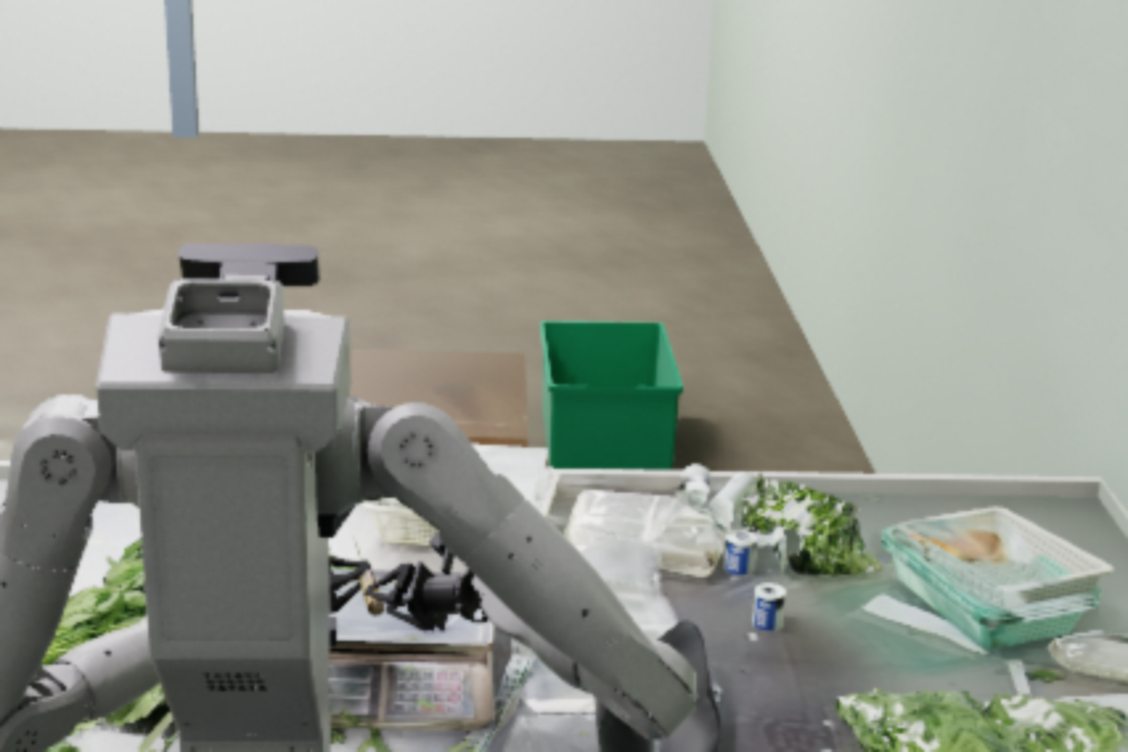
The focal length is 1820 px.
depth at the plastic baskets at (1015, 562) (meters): 3.37
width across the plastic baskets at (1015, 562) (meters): 0.36
